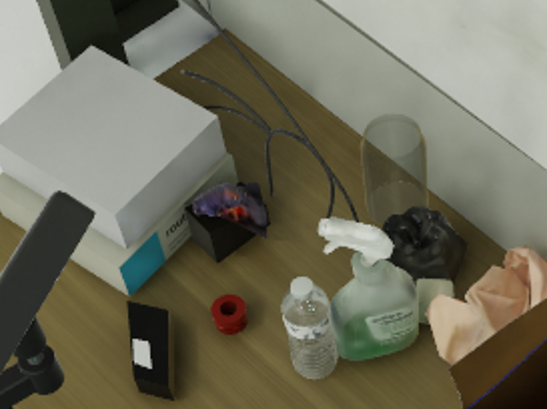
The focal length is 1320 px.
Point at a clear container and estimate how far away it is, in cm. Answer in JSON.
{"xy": [399, 185], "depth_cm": 184.3}
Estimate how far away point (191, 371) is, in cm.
180.5
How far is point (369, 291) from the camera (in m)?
1.692
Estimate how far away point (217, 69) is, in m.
2.118
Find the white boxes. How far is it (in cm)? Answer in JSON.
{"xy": [105, 153], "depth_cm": 183.1}
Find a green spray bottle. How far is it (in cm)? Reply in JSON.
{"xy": [385, 319], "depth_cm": 173.0}
